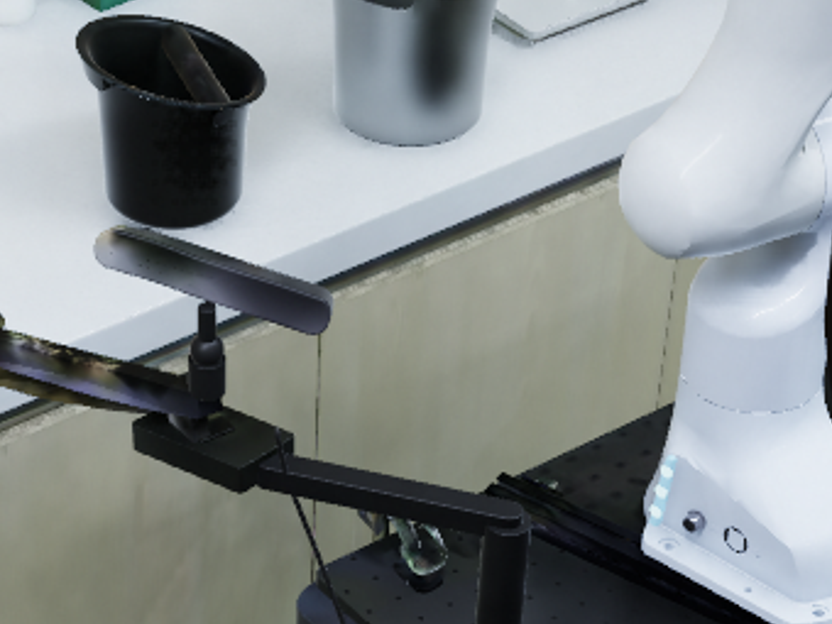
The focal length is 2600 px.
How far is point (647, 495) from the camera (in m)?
2.14
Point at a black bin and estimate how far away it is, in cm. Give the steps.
Position in the image: (199, 74)
Endpoints: (171, 20), (171, 230)
Apparent span = 230 - 20 = 210 px
True span ≈ 19.9 cm
Distance from the camera = focal length × true span / apparent span = 2600 × 19.9 / 210 = 246.4 cm
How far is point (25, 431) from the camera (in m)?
2.30
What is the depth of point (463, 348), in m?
2.60
